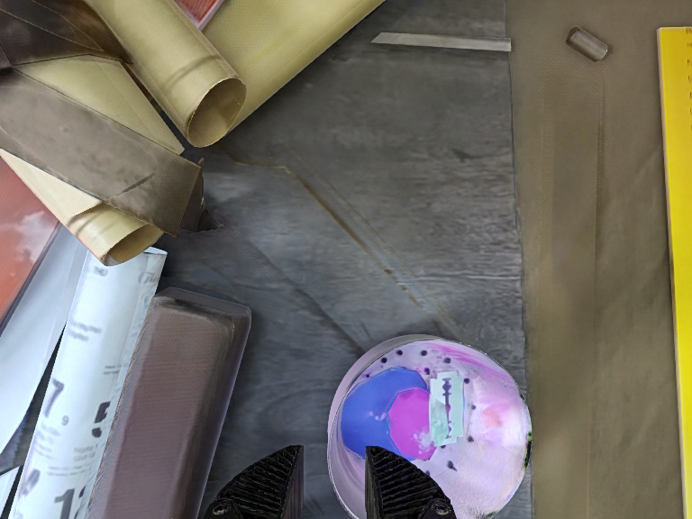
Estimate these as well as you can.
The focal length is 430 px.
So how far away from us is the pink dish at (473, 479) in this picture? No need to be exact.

Maybe 10 inches.

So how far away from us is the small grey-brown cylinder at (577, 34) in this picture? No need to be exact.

Maybe 10 inches.

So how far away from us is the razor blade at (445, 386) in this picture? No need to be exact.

Maybe 10 inches.

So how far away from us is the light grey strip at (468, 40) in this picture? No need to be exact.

Maybe 10 inches.

